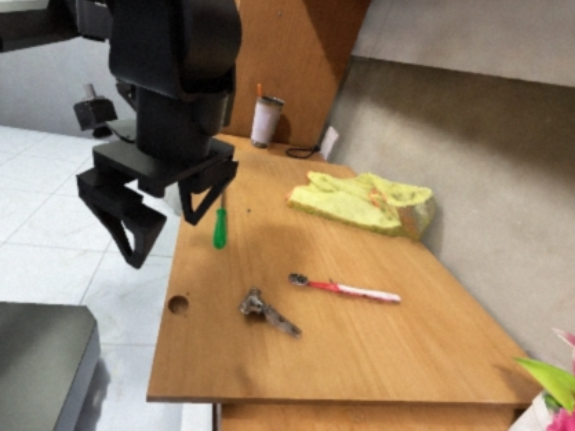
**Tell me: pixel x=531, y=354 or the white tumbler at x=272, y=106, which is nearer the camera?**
Pixel x=531, y=354

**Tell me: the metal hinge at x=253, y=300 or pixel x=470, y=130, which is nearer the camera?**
The metal hinge at x=253, y=300

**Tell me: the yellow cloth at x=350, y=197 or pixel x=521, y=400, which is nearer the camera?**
Pixel x=521, y=400

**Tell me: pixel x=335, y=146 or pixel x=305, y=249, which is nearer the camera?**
Pixel x=305, y=249

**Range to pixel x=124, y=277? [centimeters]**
131.7 cm

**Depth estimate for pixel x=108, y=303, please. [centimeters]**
117.3 cm

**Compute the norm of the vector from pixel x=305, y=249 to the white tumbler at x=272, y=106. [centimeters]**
55.8 cm

